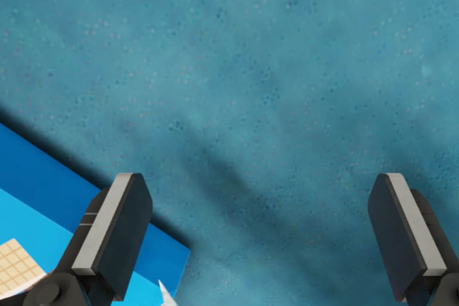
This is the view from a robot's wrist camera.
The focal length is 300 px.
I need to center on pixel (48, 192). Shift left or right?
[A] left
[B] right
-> A
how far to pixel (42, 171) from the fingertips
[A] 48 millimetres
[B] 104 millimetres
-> B
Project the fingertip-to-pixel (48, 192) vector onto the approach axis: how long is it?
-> 6 millimetres
